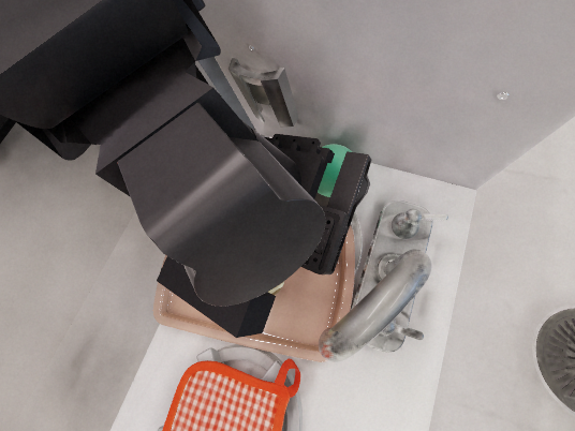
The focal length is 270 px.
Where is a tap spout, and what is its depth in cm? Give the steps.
Location: (402, 273)
Endpoints: (326, 359), (426, 254)
Span in the image = sqrt((426 - 326)^2 + (359 - 254)^2) = 145 px
Real span: about 8.7 cm
Depth = focal length * real span / span in the image = 270 * 8.7 / 145 = 16.2 cm
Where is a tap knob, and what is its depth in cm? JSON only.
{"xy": [412, 221], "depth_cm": 25.6}
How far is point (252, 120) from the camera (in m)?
0.350
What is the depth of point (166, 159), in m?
0.088
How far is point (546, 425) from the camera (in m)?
0.596
